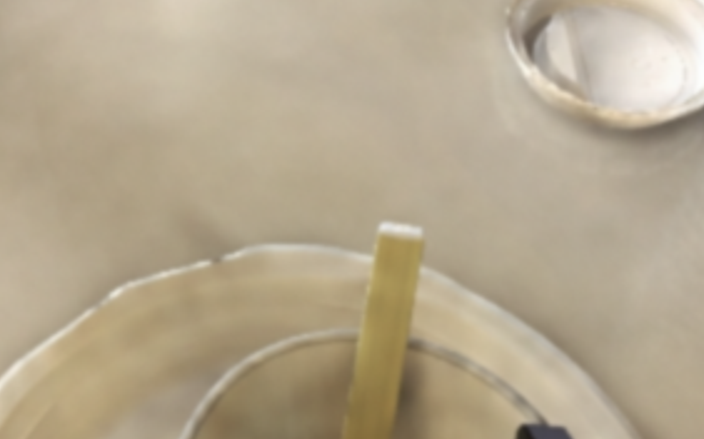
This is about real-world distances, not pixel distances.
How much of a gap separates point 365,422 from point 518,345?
114 mm

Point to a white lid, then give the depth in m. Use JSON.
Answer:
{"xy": [590, 63], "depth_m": 0.447}

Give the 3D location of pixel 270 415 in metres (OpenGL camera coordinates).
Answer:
(-0.020, -0.046, -0.245)

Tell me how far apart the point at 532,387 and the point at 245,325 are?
97 mm

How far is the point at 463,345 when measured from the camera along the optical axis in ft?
1.13

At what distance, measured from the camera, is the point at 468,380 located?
23.2cm

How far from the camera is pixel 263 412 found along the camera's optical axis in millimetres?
242

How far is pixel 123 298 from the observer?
0.34 meters

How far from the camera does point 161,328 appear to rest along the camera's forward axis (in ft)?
1.13

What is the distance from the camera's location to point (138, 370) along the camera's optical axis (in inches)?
13.49

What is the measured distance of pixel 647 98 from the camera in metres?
0.44

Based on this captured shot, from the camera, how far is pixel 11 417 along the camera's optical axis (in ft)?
1.03

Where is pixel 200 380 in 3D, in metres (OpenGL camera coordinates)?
(-0.052, -0.055, -0.348)
